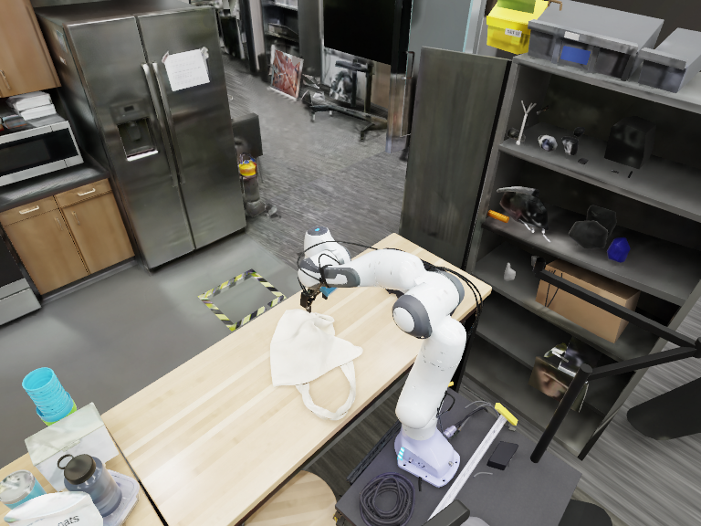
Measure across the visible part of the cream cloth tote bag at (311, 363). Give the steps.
Real size ≈ 33.5 cm
Endpoints: (270, 355), (354, 373)
Size in the image = √((354 - 270)² + (373 - 355)²) = 86 px
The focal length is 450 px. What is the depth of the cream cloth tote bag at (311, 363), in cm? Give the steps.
Distance from the camera = focal length × real size / size in the image = 450 × 33.5 / 86 = 175.3 cm
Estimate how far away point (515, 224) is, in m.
2.28
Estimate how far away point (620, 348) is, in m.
2.11
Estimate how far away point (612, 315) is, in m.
2.06
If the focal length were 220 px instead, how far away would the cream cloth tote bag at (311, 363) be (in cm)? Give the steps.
Distance from the camera = focal length × real size / size in the image = 220 × 33.5 / 86 = 85.7 cm
